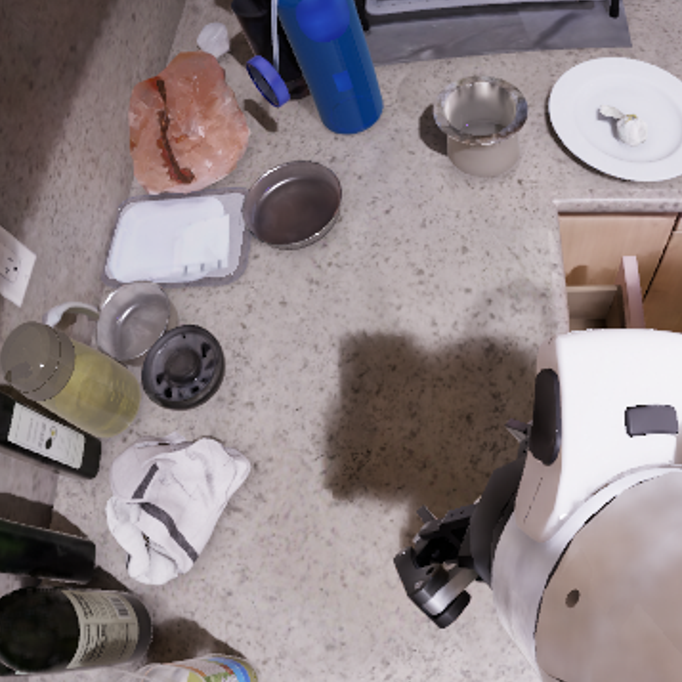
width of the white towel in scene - 13.1cm
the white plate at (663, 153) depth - 65.1cm
